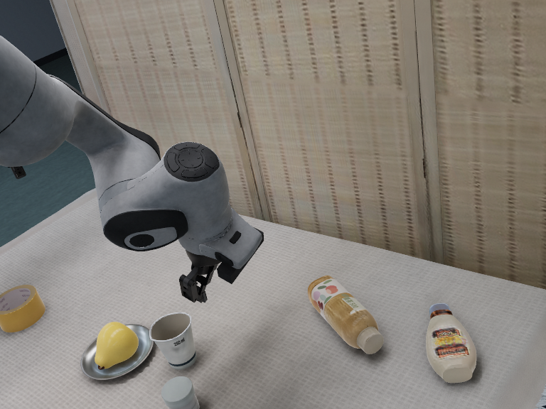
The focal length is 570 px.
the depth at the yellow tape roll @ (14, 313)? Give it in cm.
120.3 centimetres.
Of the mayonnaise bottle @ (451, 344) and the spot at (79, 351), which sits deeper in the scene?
The spot at (79, 351).
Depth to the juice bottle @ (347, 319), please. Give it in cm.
97.1 centimetres.
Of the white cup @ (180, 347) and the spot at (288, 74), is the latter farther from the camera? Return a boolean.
True
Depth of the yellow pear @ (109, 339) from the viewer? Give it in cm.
104.2 centimetres.
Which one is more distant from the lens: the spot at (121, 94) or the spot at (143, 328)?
The spot at (121, 94).
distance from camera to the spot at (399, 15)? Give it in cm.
106.8 centimetres.
